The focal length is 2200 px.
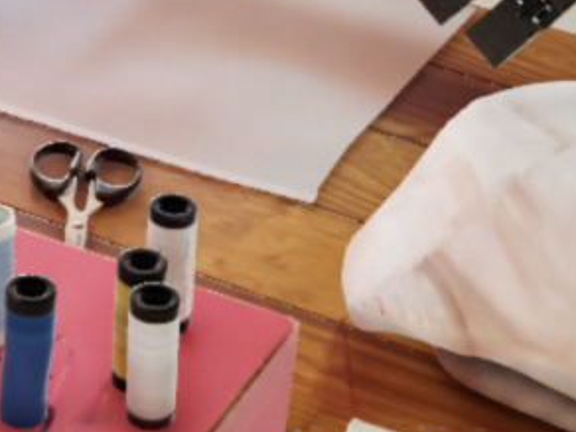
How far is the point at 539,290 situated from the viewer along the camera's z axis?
1012 mm

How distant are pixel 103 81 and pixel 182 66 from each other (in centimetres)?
5.1

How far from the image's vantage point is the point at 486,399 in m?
1.03

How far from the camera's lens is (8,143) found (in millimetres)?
1185

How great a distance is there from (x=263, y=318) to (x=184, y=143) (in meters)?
0.33

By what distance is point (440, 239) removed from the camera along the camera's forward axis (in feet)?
3.37

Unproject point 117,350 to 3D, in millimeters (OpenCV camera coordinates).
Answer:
(-64, 50, 823)

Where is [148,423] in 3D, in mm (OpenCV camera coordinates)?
(-51, 76, 811)

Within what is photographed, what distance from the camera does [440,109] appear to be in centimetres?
126.2

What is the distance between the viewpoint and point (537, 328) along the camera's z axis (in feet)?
3.31

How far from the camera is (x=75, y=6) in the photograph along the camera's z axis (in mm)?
1322

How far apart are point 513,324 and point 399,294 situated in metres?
0.05

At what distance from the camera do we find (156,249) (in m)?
0.84

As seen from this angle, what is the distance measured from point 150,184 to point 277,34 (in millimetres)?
190
